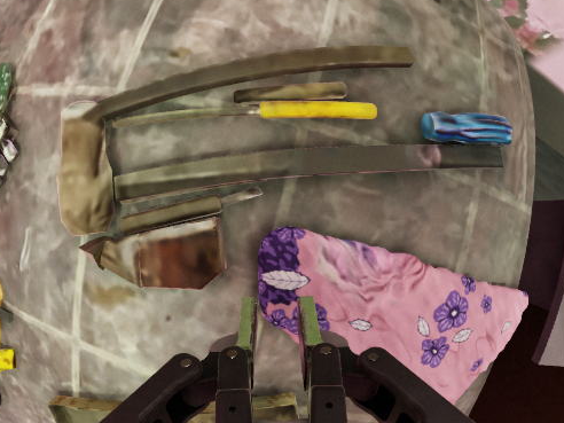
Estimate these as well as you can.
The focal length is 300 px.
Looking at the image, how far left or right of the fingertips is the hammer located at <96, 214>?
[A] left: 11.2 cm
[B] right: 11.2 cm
[A] left: 11.2 cm
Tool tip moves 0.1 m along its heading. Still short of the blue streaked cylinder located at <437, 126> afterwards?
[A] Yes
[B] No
[B] No
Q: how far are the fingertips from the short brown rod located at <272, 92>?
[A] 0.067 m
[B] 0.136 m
[B] 0.136 m
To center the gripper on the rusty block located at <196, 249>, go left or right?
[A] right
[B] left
[B] left
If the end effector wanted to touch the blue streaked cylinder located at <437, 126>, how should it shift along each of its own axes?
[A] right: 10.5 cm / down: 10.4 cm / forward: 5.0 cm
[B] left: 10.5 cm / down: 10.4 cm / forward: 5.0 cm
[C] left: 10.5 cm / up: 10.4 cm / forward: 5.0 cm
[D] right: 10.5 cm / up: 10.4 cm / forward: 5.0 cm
[D] right: 10.5 cm / up: 10.4 cm / forward: 5.0 cm
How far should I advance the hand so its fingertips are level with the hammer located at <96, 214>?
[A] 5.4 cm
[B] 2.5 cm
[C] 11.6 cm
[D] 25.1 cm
[B] 2.5 cm
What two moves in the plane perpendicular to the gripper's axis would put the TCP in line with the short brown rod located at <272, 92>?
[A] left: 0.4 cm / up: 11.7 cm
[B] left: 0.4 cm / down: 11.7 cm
[A] left: 0.4 cm / up: 11.7 cm
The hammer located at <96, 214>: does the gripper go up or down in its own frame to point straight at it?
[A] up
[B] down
[A] up
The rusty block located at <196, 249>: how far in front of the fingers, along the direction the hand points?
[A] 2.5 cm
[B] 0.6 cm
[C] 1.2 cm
[A] 2.5 cm
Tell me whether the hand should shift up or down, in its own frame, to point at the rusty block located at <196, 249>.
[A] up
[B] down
[A] up
